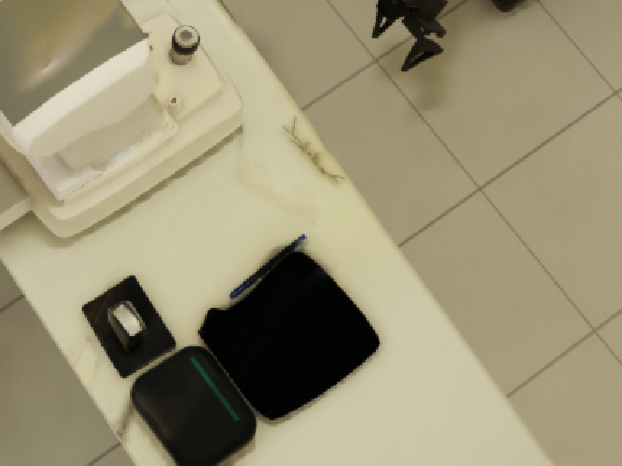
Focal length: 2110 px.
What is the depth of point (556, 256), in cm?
410.6
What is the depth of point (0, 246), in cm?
314.3
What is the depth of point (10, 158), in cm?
308.2
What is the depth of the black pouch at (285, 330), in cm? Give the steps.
Real size ≈ 18.8 cm
Edges: (254, 288), (328, 389)
Size in pixels = sqrt((328 - 254)^2 + (389 - 288)^2) = 125 px
Distance = focal length * real size / size in pixels = 2110 * 18.8 / 125 = 317.3 cm
